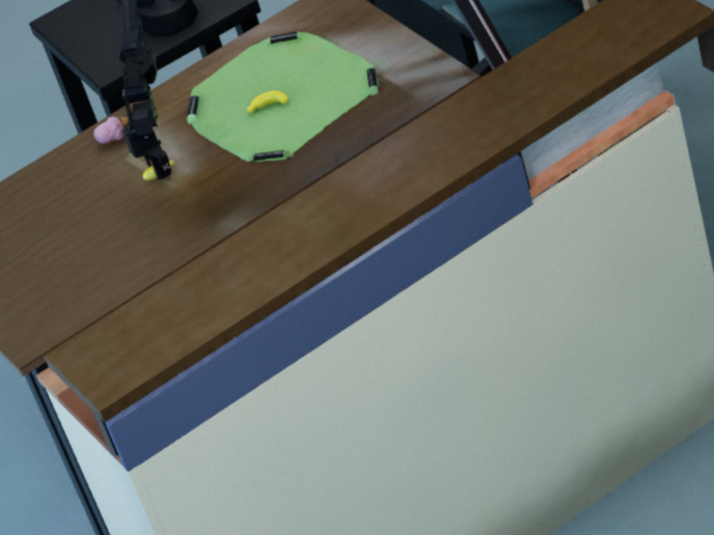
Operator: At what distance from the camera does the spot at (255, 290) appear? (Unit: metres)
Robot: 4.07 m.
Operator: How far from the camera would you say the green cloth located at (329, 74) is? (Unit: metres)
Robot: 4.58 m.
Operator: Estimate the camera's range to the spot at (234, 519). (Unit: metres)
Robot: 4.20 m.
Operator: Work out how far the spot at (206, 245) is from the camera's viewpoint. (Unit: metres)
Robot: 4.32 m.
Operator: How far off is the spot at (522, 446) from whoever took this picture? (Unit: metres)
Robot: 4.52 m.
Operator: What distance is the spot at (241, 431) from the camera at? (Unit: metres)
Robot: 4.12 m.
